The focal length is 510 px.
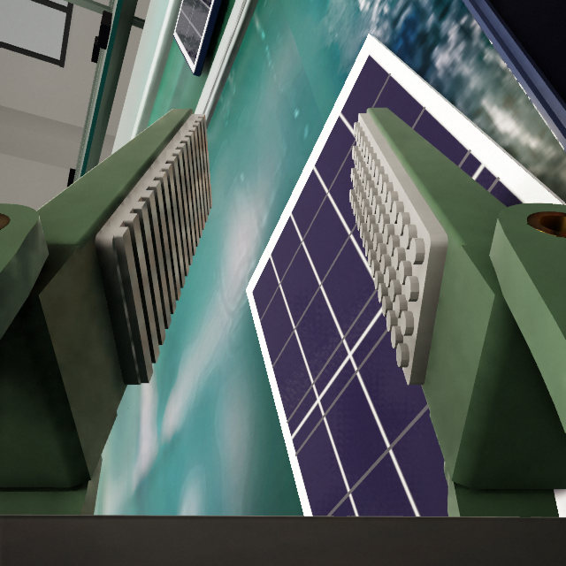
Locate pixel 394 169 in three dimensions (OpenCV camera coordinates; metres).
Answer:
(0.017, -0.017, 0.078)

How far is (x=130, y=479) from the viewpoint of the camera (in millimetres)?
514

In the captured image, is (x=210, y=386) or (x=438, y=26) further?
(x=210, y=386)

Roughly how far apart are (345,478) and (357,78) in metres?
0.16

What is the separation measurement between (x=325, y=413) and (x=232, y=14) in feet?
1.14

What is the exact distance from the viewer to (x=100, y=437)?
2.31 inches

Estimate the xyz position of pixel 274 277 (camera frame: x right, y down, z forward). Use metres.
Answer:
(-0.004, -0.003, 0.265)

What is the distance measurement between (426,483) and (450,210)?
0.360ft

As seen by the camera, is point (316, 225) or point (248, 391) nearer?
point (316, 225)

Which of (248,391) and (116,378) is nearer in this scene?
(116,378)

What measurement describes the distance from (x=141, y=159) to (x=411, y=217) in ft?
0.14

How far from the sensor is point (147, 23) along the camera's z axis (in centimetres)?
107.8

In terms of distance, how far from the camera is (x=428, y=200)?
0.213 ft

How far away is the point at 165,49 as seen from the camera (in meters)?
0.78

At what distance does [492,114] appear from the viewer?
15.0 centimetres

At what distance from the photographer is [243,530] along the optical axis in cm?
2.5

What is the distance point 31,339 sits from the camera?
0.05 meters
